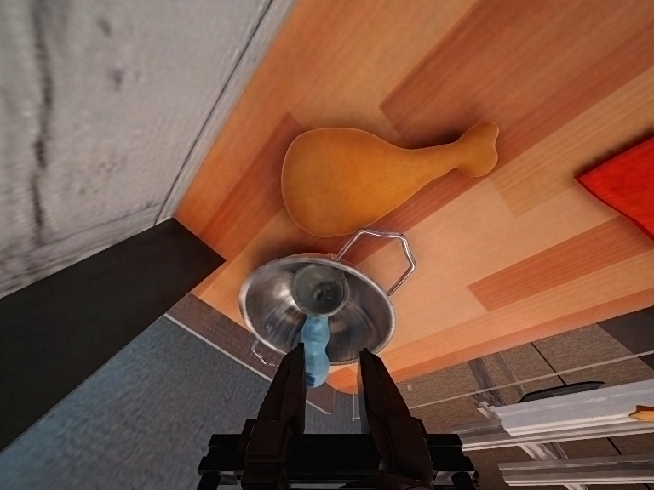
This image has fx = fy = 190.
* **the chicken drumstick located at (361, 177) z-depth:** 7.8 centimetres
* **the surface at (298, 459) vs the surface at (451, 184) closest:** the surface at (298, 459)
* **sensor-to-surface at (280, 424) distance:** 7.4 centimetres
* **the surface at (298, 459)–the chicken drumstick located at (361, 177) distance:** 10.8 centimetres
* **depth at the surface at (260, 219):** 12.5 centimetres
